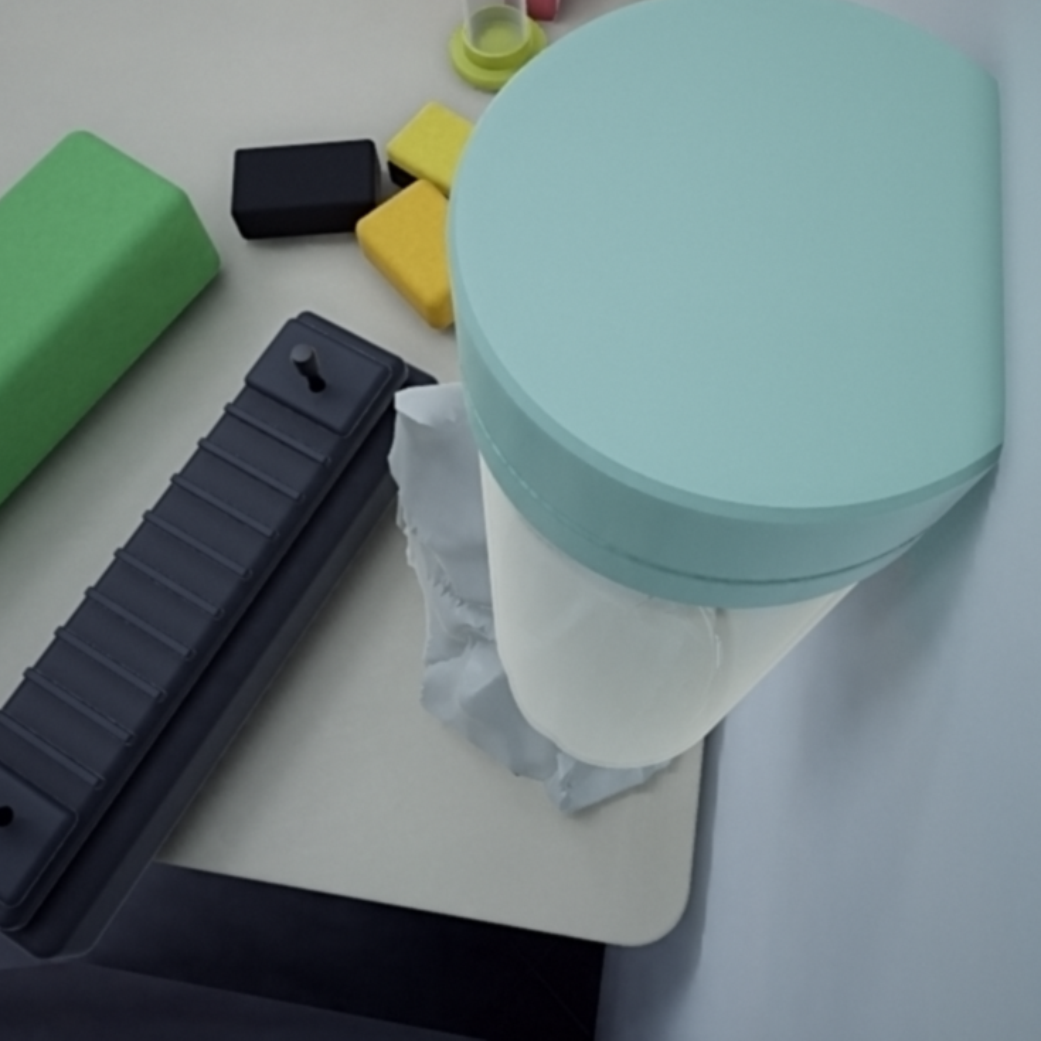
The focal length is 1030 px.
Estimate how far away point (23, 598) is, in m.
0.346
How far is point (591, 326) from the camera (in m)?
0.119
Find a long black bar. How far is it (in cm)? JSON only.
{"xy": [200, 625], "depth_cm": 29.7}
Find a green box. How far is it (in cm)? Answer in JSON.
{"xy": [4, 381], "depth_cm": 32.7}
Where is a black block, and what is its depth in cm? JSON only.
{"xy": [285, 186], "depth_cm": 38.2}
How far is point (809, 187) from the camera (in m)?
0.126
